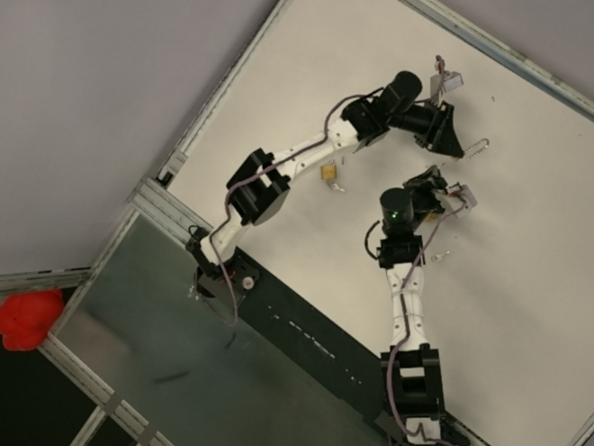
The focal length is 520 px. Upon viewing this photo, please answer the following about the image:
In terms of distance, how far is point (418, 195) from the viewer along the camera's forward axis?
101.9 cm

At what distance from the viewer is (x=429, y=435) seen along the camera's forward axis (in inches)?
37.71

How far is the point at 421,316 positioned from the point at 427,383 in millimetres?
107

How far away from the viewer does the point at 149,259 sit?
4.440 feet

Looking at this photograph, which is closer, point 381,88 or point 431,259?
point 381,88

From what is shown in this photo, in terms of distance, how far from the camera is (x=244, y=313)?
4.209 feet

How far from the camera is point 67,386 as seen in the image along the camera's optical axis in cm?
226.8

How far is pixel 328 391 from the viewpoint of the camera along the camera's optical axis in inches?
48.44

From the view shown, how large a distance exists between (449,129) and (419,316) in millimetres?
416

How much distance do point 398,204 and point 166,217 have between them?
658 mm

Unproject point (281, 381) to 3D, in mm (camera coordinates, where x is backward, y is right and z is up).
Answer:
(-1259, -38, -385)

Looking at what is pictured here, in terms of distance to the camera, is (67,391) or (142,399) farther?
(67,391)

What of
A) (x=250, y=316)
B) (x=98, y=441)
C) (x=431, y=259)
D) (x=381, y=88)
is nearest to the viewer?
(x=381, y=88)

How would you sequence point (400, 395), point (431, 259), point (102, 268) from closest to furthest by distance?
point (400, 395)
point (431, 259)
point (102, 268)

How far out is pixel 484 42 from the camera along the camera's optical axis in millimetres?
1181

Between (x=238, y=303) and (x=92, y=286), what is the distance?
411mm

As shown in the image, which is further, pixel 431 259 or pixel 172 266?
pixel 172 266

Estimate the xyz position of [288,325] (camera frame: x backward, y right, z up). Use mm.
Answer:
(-1257, -20, -249)

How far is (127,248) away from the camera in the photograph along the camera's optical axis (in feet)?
4.49

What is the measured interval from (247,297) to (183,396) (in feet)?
1.00

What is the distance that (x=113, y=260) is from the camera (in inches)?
54.25

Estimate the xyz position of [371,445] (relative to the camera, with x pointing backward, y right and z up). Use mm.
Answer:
(-1203, 174, -520)

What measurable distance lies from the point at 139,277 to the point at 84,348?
0.25 meters
